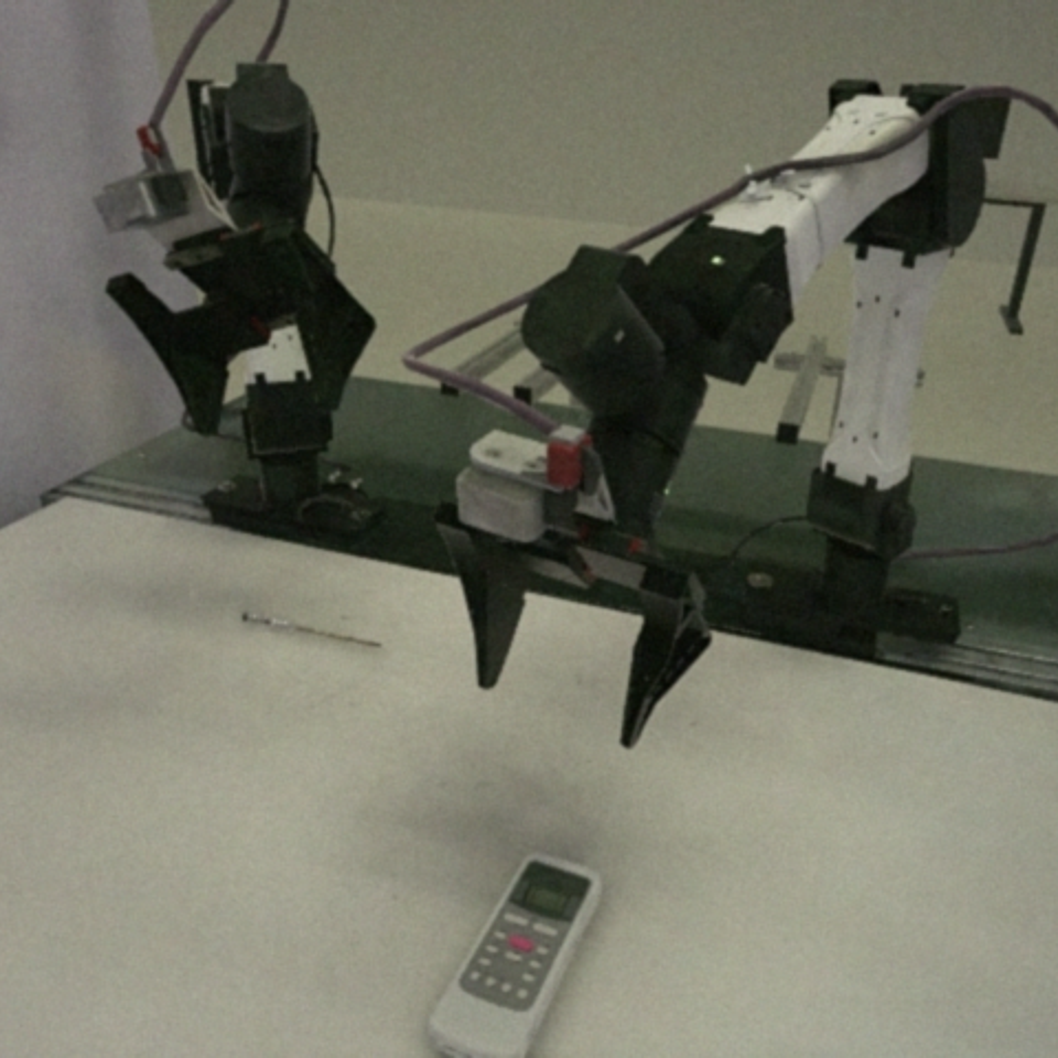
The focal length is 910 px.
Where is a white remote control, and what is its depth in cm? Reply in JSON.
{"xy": [543, 900], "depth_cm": 55.9}
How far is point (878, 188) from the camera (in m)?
0.605
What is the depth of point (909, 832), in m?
0.649
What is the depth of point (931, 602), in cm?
87.4
